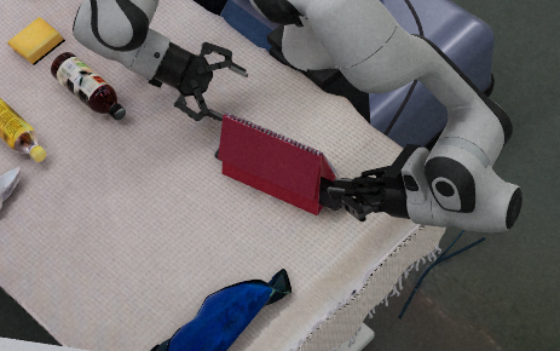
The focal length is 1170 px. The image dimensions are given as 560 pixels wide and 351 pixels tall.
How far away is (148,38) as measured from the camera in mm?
2183

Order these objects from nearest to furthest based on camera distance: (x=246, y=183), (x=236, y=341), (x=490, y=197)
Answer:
(x=490, y=197), (x=236, y=341), (x=246, y=183)

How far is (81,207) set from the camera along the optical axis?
222.6cm

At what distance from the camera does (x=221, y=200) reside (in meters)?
2.204

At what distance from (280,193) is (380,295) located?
0.908 feet

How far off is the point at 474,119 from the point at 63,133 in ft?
2.862

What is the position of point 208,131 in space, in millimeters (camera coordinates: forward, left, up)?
(2295, 140, 87)

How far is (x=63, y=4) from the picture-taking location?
8.255 ft

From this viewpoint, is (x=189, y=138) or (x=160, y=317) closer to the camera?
(x=160, y=317)

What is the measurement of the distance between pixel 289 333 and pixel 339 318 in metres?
0.111

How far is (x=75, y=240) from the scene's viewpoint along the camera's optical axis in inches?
86.10

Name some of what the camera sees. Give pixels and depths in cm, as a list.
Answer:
- desk calendar (287, 172): 210.9 cm
- yellow sponge (32, 49): 241.8 cm
- dark brown bottle (80, 87): 231.4 cm

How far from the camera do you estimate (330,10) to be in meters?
1.693

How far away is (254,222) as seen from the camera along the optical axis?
2.171 m

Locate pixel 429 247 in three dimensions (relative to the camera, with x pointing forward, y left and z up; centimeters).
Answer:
(227.1, -29.0, -13.9)

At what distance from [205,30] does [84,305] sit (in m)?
0.659

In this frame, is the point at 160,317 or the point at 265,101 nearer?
the point at 160,317

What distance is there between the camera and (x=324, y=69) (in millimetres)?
2324
